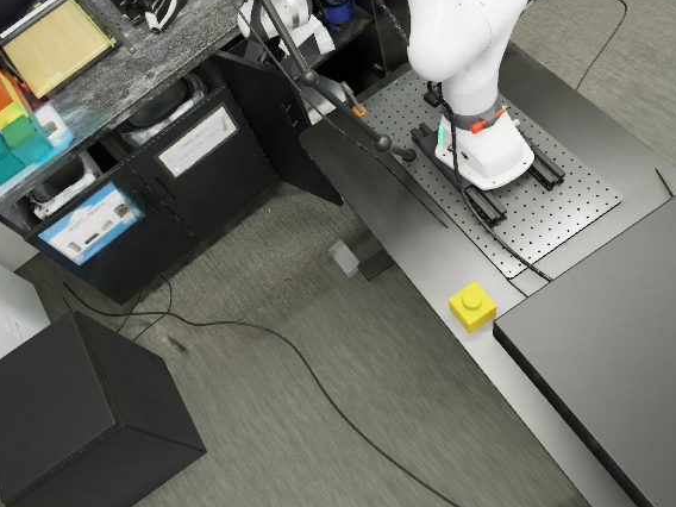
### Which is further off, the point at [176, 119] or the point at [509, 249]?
The point at [176, 119], by depth.

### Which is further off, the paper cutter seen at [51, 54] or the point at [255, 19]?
The paper cutter seen at [51, 54], by depth.

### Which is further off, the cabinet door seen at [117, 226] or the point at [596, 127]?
The cabinet door seen at [117, 226], by depth.

